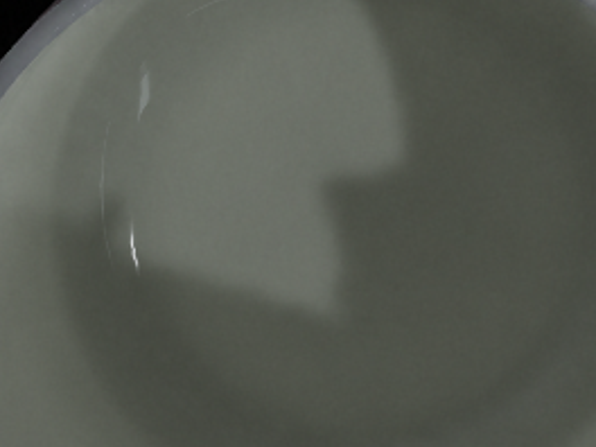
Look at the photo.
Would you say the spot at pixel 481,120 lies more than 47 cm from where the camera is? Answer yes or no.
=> No
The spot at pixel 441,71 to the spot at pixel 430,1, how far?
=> 1.0 cm
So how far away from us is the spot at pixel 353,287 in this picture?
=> 21.1 cm
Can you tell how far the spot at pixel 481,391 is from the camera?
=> 21.2 cm
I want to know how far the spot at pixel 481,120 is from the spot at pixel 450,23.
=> 1.5 cm
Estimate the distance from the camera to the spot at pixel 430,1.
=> 20.3 cm
